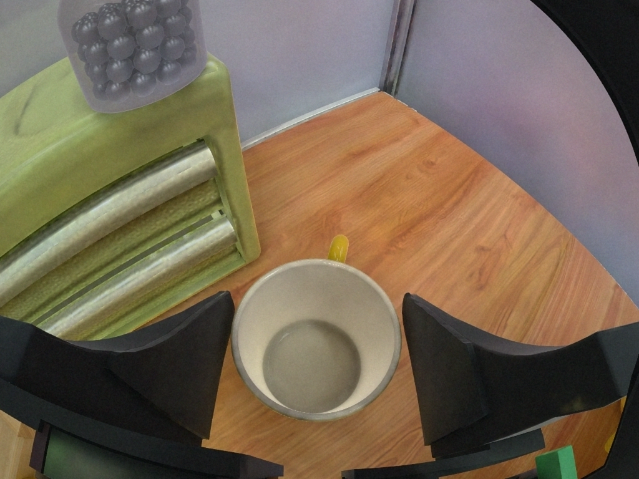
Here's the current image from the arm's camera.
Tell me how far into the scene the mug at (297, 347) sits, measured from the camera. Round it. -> approx. 22 cm
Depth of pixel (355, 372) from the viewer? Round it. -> approx. 21 cm
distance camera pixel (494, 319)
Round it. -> approx. 24 cm
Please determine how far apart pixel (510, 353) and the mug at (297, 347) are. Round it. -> approx. 17 cm
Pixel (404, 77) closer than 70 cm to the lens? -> yes
